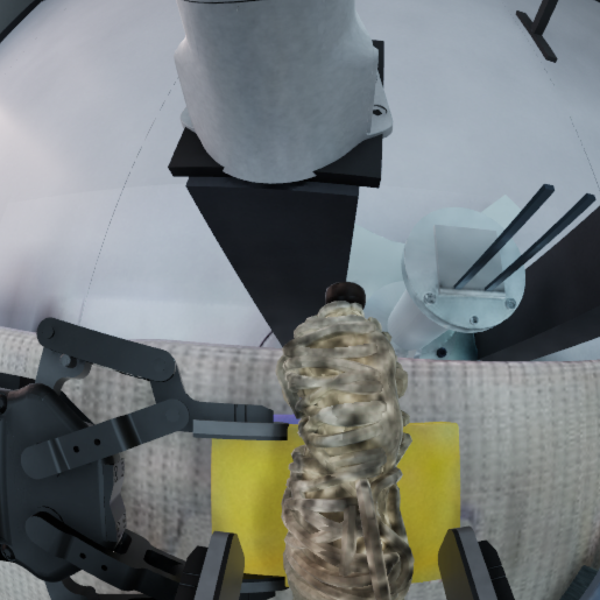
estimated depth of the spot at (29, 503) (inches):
4
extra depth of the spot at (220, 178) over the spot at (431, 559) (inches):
6
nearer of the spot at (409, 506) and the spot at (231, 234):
spot at (409, 506)
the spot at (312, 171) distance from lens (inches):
10
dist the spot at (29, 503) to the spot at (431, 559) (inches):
6
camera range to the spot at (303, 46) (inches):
6
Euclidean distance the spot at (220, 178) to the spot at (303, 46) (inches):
5
